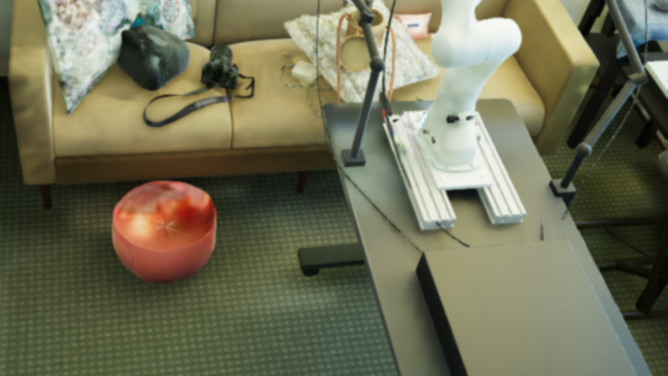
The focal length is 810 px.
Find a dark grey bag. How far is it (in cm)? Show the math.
Location: (159, 64)
Opposite edges: (126, 29), (174, 77)
Apparent size = √((174 − 126)² + (77 − 29)²) = 68 px
Real size ≈ 22.8 cm
Distance = focal length × real size ÷ apparent size = 810 × 22.8 ÷ 68 = 271.6 cm
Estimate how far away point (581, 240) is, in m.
2.20
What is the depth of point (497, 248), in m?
2.05
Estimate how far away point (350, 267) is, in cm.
294.9
